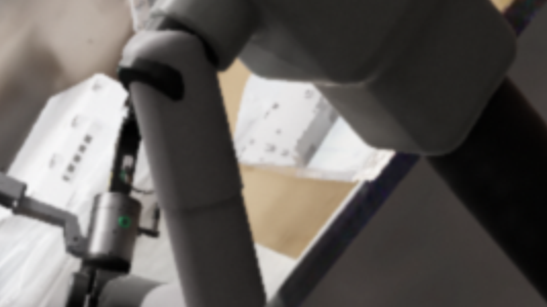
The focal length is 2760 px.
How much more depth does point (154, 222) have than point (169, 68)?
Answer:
About 0.44 m.
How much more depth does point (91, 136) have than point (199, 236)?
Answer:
About 0.69 m.
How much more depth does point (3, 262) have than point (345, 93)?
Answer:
About 0.48 m.
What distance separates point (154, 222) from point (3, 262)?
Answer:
About 0.31 m.
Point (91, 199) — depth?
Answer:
About 3.42 m.
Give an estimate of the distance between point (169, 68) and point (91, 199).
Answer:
About 0.71 m.
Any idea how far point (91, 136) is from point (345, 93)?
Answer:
About 0.62 m.
